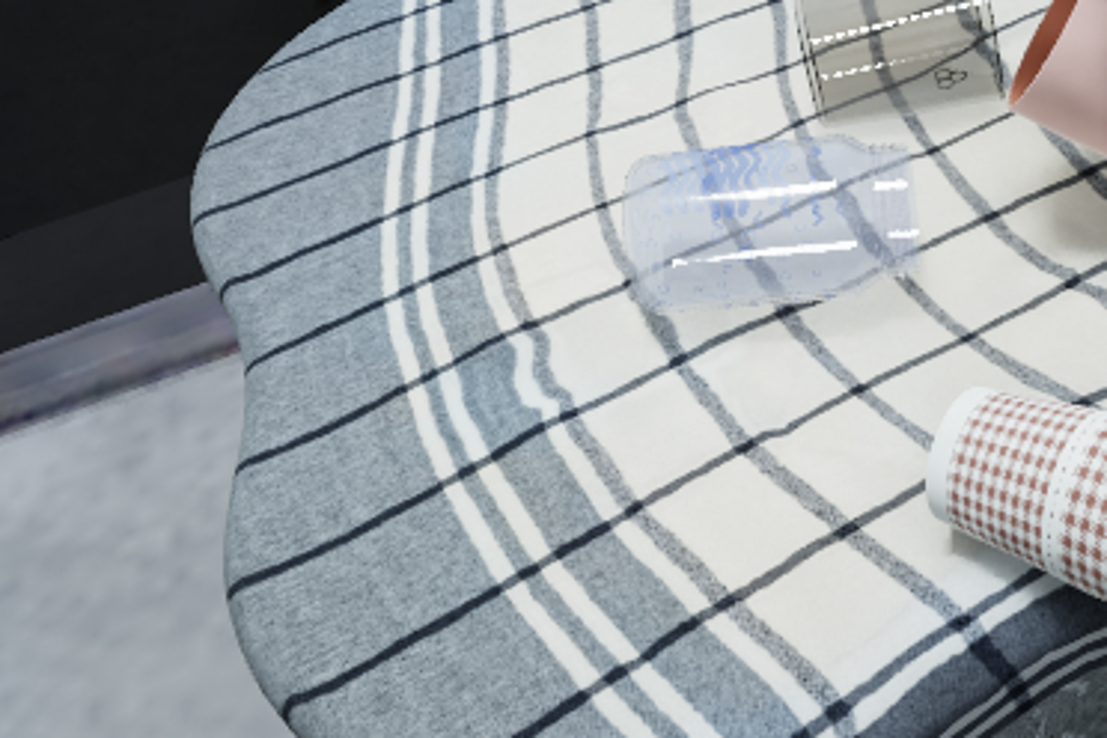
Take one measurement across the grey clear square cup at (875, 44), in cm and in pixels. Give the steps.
Real span ≈ 9.1 cm
Endpoints: (803, 59), (993, 21)
Apparent span = √((993 - 803)² + (59 - 21)²) = 194 px
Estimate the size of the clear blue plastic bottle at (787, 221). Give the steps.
Real span ≈ 12.2 cm
Endpoints: (625, 238), (915, 208)
Apparent span = √((915 - 625)² + (238 - 208)²) = 292 px
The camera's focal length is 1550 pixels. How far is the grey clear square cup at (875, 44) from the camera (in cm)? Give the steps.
Depth = focal length · real span / apparent span = 1550 · 9.1 / 194 = 72.7 cm
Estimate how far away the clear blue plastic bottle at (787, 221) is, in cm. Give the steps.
Depth = focal length · real span / apparent span = 1550 · 12.2 / 292 = 64.8 cm
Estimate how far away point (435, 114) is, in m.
0.838
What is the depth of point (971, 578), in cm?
56.2
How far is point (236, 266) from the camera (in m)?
0.768
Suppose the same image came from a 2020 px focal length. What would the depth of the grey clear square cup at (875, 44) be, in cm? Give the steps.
Depth = focal length · real span / apparent span = 2020 · 9.1 / 194 = 94.8 cm
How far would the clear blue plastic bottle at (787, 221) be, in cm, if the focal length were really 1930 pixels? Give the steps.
Depth = focal length · real span / apparent span = 1930 · 12.2 / 292 = 80.6 cm
